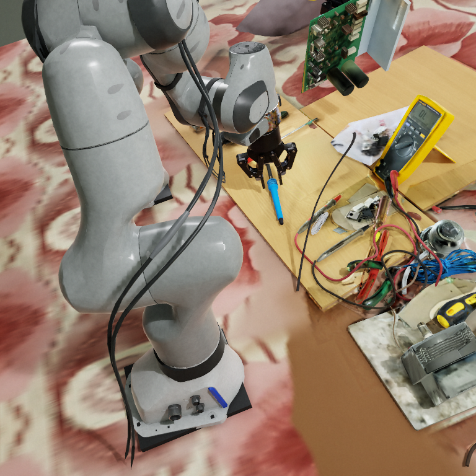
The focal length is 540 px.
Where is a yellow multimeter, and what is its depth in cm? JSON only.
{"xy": [403, 150], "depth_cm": 117.9}
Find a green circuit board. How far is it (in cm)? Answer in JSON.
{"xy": [362, 35], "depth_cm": 122.7}
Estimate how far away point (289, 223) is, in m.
1.203
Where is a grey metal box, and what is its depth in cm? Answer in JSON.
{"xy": [441, 349], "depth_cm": 84.3}
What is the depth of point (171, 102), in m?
1.018
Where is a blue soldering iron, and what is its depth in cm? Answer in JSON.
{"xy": [271, 181], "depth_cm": 127.2}
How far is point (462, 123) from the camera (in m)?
1.316
